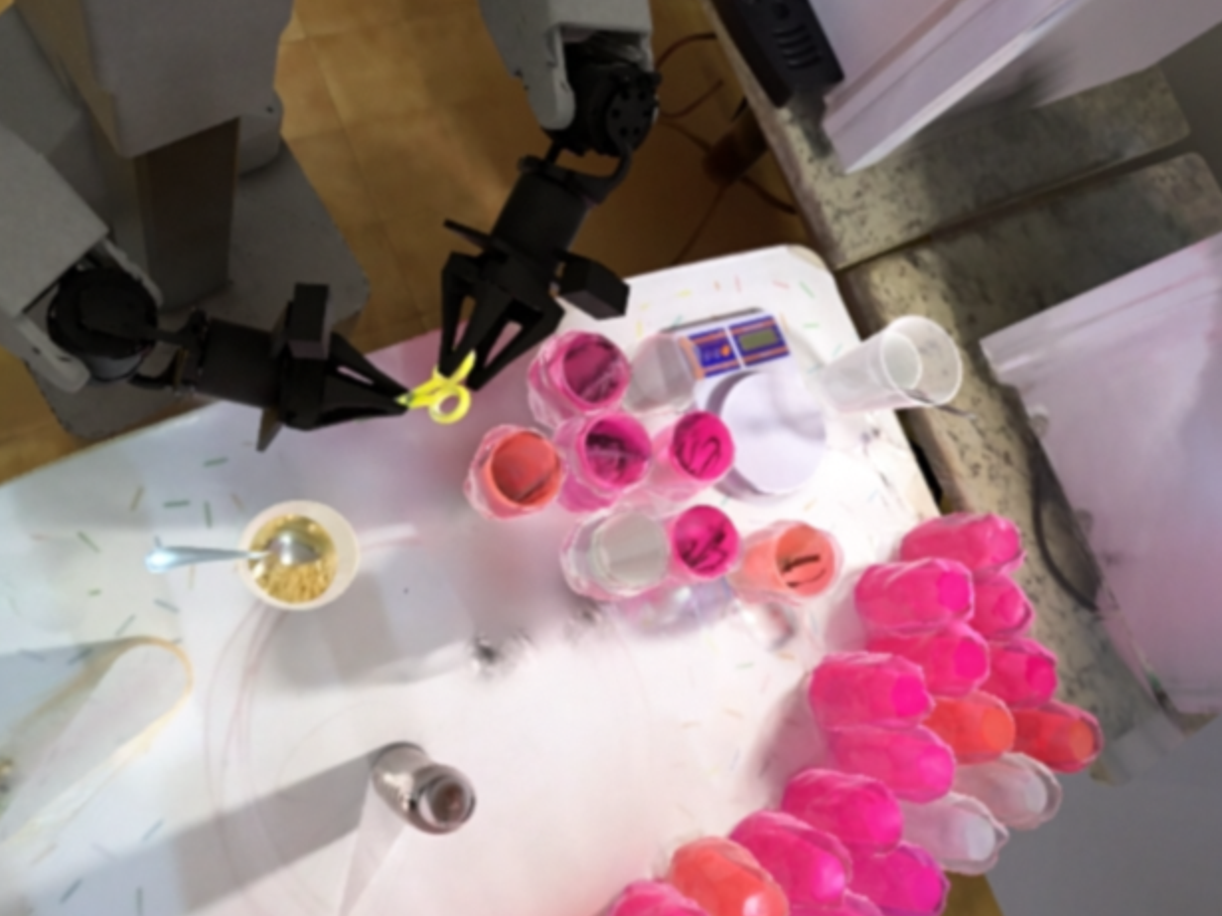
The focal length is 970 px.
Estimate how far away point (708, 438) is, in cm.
103.6
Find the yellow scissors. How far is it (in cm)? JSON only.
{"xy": [446, 390], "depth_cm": 70.9}
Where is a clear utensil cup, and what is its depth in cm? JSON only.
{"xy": [871, 382], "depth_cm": 109.6}
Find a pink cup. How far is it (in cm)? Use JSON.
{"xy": [676, 442], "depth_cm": 107.7}
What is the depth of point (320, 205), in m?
1.524
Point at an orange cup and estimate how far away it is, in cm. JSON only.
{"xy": [515, 479], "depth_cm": 103.3}
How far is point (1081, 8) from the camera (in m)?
0.940
